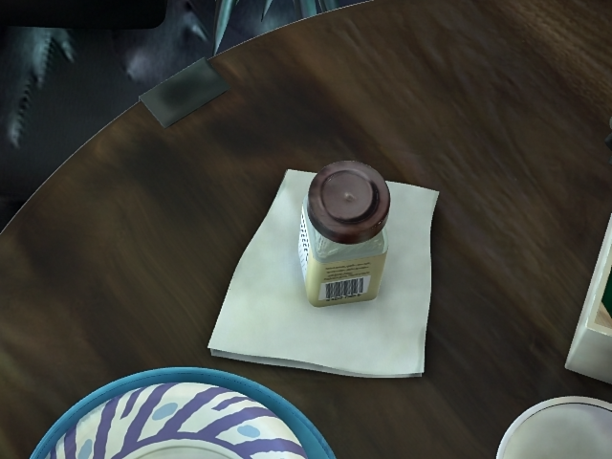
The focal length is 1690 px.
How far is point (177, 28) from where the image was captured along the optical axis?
1862 mm

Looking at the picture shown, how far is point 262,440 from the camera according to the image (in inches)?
34.77

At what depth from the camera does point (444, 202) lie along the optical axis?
1.03 meters

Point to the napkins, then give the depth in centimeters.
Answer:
(275,292), 98.5 centimeters

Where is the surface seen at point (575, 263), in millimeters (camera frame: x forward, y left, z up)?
(1019, -162, -20)

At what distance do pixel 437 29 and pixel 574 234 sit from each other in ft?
0.54

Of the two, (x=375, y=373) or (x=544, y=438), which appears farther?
(x=375, y=373)

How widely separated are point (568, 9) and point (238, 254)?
0.913 ft

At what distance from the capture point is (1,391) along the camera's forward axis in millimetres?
966

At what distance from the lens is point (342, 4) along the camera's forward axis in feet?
6.18

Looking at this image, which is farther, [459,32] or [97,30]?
[97,30]

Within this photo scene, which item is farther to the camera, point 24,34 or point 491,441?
point 24,34

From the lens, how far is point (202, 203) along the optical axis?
3.363 ft

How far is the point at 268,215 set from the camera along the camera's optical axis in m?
1.00

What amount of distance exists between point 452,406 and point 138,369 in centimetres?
18.2

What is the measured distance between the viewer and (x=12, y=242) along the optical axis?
1.01 meters

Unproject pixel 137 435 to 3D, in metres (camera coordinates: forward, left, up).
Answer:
(0.903, 0.090, -0.110)

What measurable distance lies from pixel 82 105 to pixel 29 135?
6.6 cm
